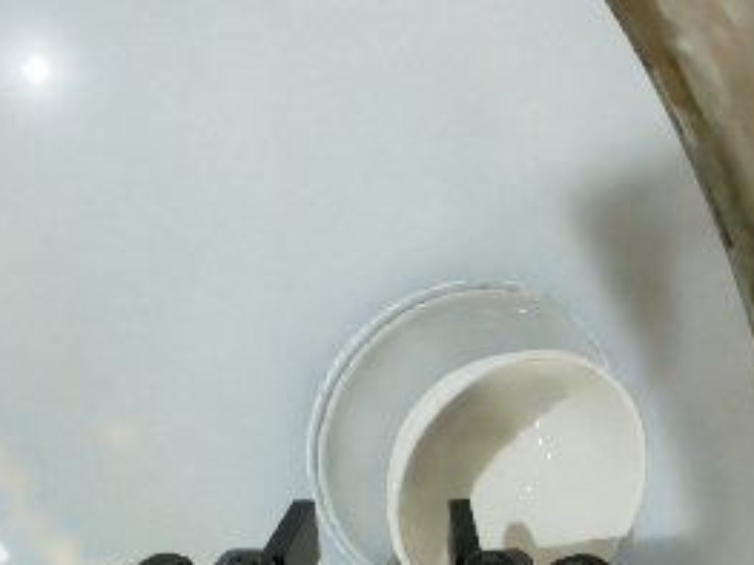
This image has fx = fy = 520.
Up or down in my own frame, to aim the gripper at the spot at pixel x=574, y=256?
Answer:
up
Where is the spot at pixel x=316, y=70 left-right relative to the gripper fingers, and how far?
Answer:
3.8 cm left
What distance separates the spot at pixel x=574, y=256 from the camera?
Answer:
~26.4 cm
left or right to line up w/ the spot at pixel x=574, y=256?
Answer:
right
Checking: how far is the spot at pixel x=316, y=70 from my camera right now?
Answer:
~22.9 cm
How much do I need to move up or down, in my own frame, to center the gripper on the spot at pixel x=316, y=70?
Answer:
17.9 cm up
